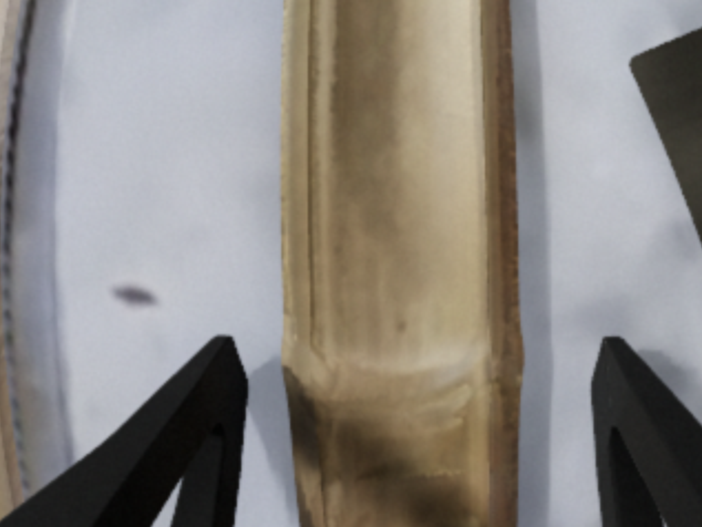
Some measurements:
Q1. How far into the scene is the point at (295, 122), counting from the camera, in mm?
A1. 104 mm

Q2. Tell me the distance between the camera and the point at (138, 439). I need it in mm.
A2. 77 mm

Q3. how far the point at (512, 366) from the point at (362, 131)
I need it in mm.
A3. 47 mm

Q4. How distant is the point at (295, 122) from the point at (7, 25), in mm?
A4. 68 mm

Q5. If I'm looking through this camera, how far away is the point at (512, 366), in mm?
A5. 101 mm

